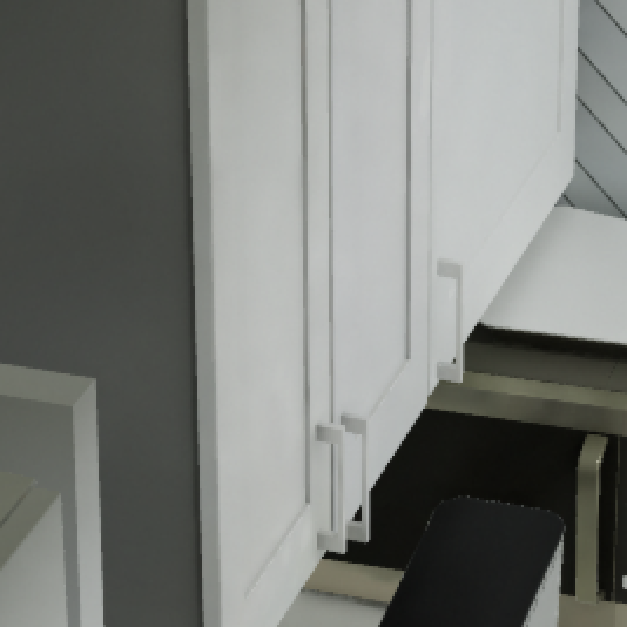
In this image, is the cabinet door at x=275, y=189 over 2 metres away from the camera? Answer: Yes.
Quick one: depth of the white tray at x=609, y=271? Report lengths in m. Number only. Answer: 4.53
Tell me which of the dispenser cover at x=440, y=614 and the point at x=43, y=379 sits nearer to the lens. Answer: point at x=43, y=379
